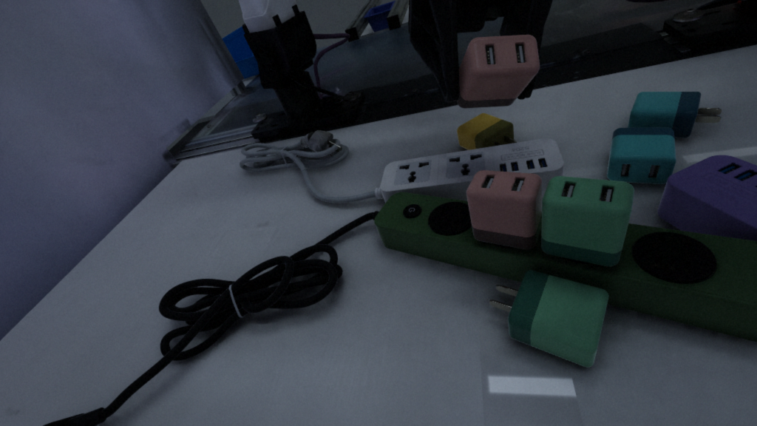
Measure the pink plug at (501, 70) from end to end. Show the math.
Actual size ≈ 4.9 cm
Edges: (459, 73), (539, 69)
Size in the image = √((539 - 459)² + (73 - 69)²) = 80 px
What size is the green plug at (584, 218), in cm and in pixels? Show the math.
Actual size ≈ 5.0 cm
Edges: (576, 260), (592, 179)
Size in the image = √((592 - 576)² + (260 - 179)²) = 83 px
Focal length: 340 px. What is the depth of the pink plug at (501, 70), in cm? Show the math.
Distance = focal length × actual size / size in the image = 340 × 4.9 / 80 = 20.8 cm
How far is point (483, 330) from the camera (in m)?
0.224
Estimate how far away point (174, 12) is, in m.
0.677
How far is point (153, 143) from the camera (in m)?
0.609
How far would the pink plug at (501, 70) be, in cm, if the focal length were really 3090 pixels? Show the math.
Distance = focal length × actual size / size in the image = 3090 × 4.9 / 80 = 189.3 cm
